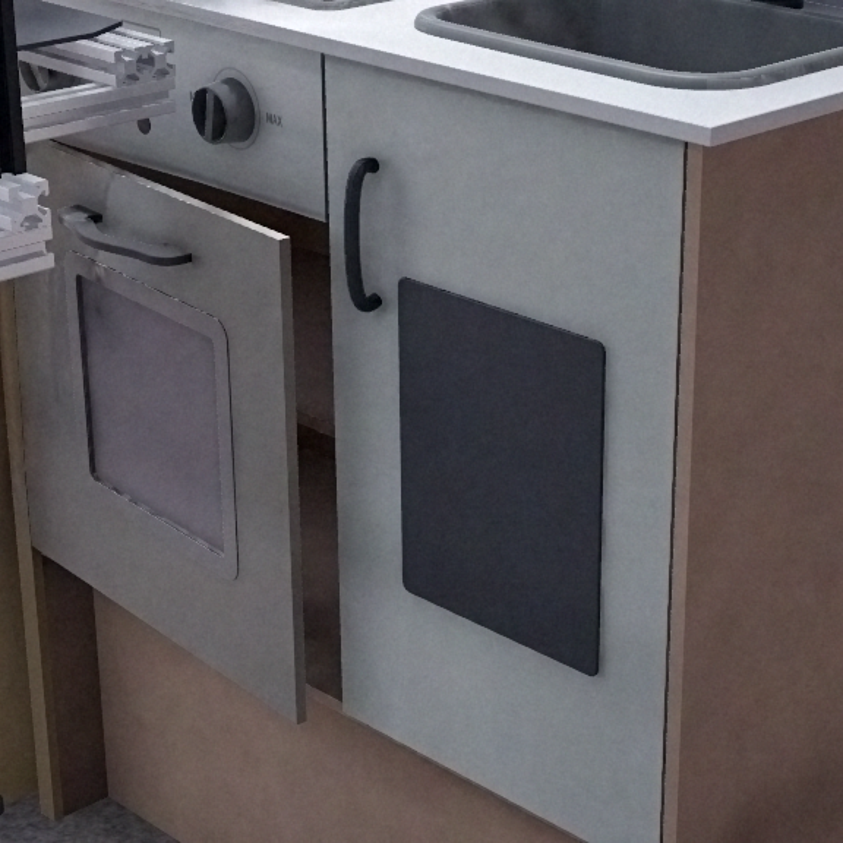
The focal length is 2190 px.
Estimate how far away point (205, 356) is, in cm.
137.5
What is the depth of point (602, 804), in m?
1.253
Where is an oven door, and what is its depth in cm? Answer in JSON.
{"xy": [180, 309], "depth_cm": 137.6}
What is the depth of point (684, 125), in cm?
106.3
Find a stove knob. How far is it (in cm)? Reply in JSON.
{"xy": [227, 123], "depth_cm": 129.7}
